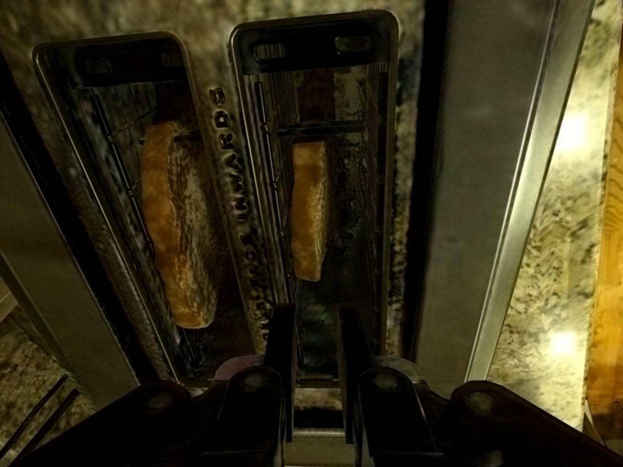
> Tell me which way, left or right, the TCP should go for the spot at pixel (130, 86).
Left, that's it.
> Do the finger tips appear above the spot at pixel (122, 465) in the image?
Yes.
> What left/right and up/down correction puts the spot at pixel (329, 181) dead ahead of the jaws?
0.6 cm right and 4.3 cm up, then it's aligned.
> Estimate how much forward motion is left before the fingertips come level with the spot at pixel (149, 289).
Approximately 3.3 cm.
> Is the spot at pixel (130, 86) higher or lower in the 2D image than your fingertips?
The spot at pixel (130, 86) is higher in the 2D image.
